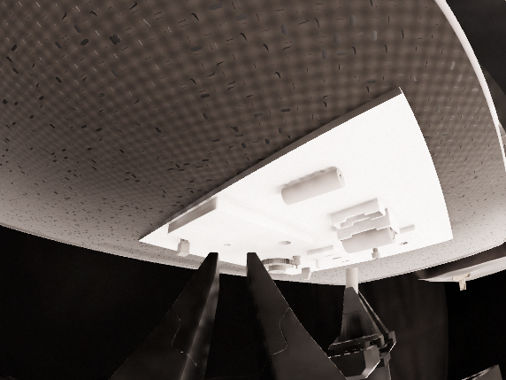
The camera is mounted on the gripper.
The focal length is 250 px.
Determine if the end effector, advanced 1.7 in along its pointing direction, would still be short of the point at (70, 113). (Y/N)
Y.
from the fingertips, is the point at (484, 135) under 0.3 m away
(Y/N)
Y.
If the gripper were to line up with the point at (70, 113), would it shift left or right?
Left.
